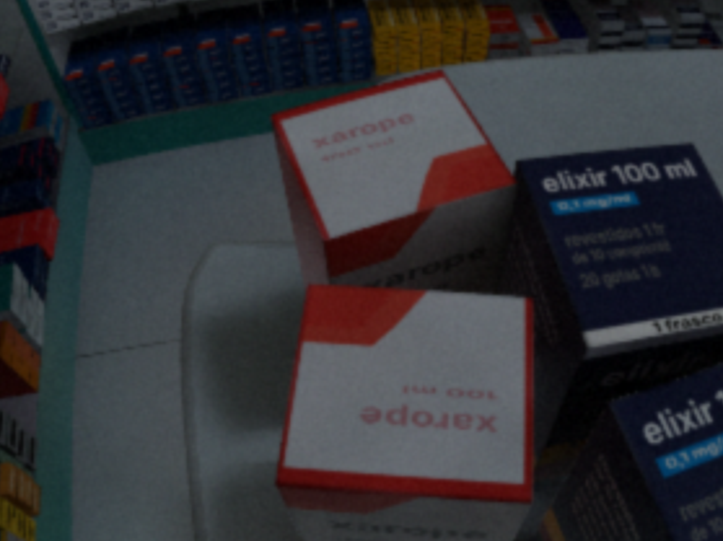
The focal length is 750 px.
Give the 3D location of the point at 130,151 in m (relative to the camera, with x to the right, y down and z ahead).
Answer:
(-0.461, -0.247, 1.458)

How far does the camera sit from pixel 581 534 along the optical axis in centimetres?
21.7

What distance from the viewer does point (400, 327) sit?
0.193 m

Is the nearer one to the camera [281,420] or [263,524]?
[263,524]

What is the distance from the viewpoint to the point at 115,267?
4.295 feet

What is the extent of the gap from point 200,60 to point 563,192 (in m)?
1.218

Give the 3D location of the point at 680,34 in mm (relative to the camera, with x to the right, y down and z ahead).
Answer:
(633, -499, 1392)

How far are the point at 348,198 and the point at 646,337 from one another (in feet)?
0.304

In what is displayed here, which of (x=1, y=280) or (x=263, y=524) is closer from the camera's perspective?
(x=263, y=524)

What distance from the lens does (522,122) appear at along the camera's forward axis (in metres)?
0.401

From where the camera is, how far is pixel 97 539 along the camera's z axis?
1.015 m

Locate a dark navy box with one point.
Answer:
(713, 472)

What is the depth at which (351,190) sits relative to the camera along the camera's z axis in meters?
0.221

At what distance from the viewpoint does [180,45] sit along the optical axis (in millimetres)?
1314

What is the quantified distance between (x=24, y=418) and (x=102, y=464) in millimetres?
151

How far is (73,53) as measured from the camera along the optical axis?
1335 millimetres

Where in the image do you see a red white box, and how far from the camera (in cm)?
(400, 195), 21.9 cm

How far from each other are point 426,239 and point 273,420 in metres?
0.121
